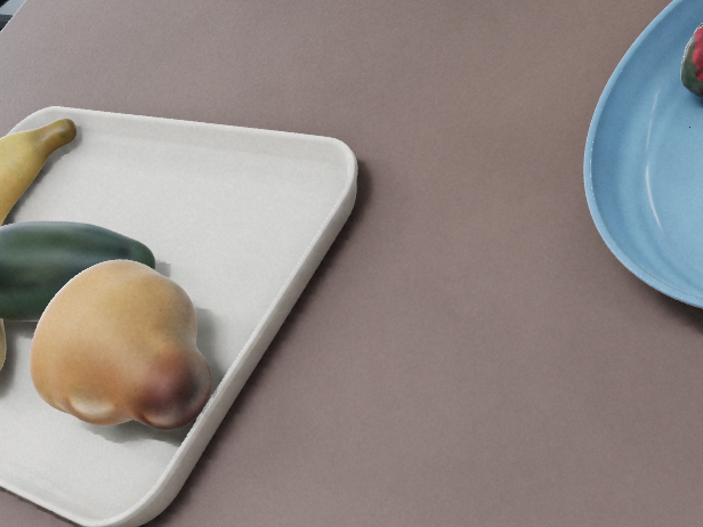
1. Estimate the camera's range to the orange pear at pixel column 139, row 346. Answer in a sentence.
It's 627 mm away.
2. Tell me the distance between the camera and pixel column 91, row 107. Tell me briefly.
Somewhere near 885 mm.
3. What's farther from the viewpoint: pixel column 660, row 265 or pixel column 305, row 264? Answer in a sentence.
Pixel column 305, row 264 is the more distant one.
